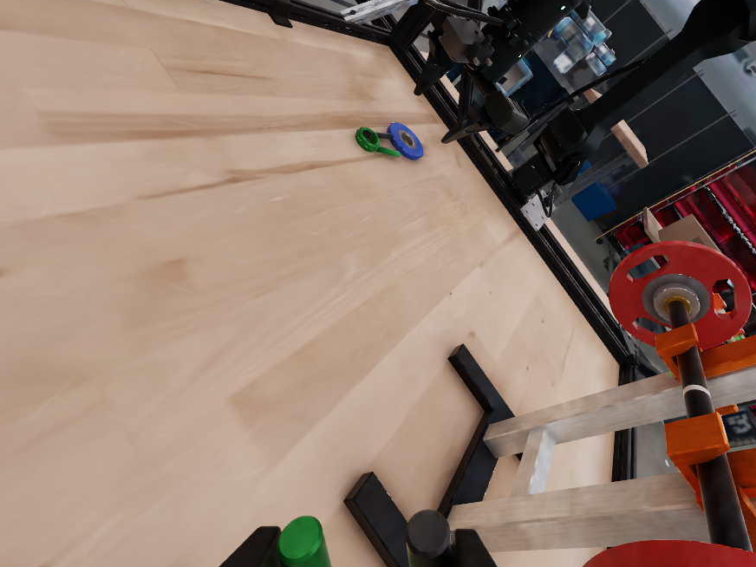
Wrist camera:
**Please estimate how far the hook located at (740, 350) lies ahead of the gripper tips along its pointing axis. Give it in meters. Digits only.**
0.147

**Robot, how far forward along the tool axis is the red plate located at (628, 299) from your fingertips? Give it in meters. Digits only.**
0.248

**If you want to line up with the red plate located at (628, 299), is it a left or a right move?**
right

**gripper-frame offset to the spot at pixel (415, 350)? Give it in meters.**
right 0.010, down 0.073, forward 0.269

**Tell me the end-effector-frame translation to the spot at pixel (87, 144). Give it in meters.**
left 0.205, up 0.103, forward 0.184

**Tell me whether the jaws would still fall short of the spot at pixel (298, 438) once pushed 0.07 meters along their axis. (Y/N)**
Y

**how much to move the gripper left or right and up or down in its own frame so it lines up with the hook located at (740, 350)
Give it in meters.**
right 0.201, down 0.021

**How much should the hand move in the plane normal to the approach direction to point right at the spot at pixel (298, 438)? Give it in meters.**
left 0.065, down 0.084

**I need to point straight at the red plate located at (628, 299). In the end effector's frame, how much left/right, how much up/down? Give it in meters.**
right 0.192, down 0.019

